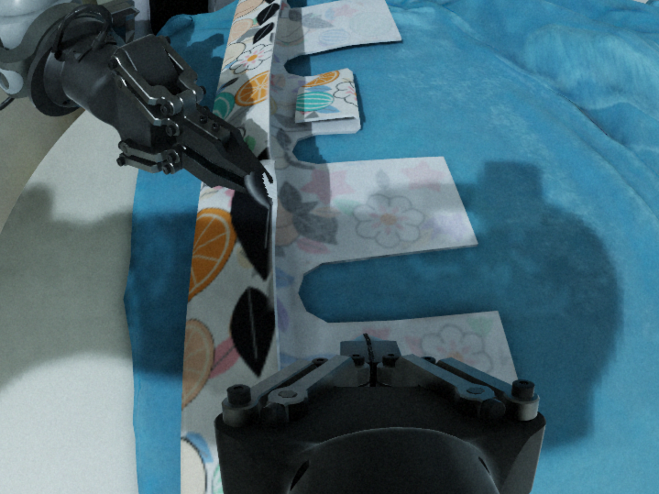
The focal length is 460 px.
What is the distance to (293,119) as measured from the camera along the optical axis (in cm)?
39.4

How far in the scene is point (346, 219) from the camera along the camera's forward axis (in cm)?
32.1

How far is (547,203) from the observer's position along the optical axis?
13.15 inches

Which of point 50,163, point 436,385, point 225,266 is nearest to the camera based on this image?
point 436,385

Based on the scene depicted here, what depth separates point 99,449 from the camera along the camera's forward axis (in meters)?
0.232

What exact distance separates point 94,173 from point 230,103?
0.521ft

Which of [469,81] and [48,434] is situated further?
[469,81]

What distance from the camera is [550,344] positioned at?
0.258 meters

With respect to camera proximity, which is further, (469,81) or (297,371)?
(469,81)

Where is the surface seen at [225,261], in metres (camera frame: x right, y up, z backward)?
(-0.055, -0.007, -0.238)

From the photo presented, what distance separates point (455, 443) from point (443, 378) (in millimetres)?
43

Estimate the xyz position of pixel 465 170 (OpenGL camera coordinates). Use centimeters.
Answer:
(10.9, 6.4, -35.8)

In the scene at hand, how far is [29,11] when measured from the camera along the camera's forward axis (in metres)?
0.281

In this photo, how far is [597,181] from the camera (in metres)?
0.336

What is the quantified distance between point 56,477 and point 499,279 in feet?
1.029

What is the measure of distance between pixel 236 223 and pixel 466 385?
0.166 metres

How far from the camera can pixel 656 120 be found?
335 millimetres

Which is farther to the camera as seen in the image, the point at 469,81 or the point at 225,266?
the point at 469,81

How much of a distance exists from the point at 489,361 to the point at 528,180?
174 millimetres

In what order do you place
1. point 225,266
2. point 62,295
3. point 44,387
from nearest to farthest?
point 225,266, point 44,387, point 62,295

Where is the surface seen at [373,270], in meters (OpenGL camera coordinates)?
(0.029, -0.015, -0.296)

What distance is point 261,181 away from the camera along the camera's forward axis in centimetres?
24.1

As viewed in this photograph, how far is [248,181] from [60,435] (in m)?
0.197
